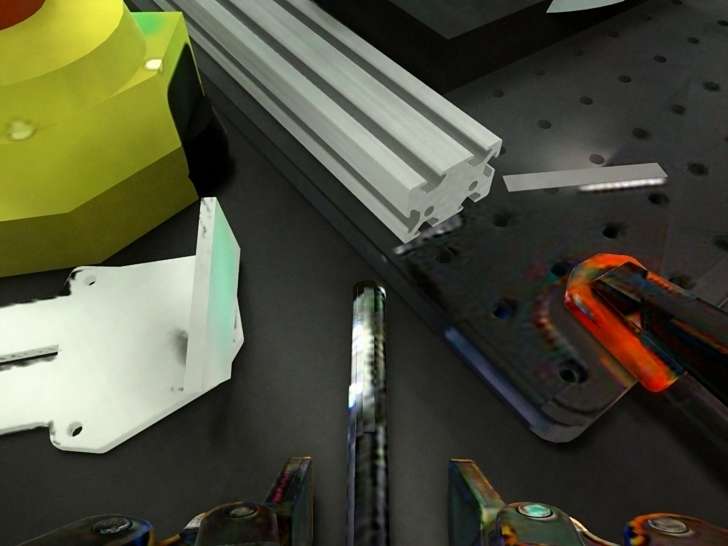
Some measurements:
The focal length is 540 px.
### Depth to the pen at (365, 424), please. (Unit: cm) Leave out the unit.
13.8

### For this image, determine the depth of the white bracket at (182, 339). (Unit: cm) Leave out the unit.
16.1

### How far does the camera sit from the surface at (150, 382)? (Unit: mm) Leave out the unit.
153

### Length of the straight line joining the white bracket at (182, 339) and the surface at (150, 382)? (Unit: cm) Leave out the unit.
1.5

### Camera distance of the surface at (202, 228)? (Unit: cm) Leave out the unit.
14.4

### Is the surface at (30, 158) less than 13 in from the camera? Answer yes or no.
yes

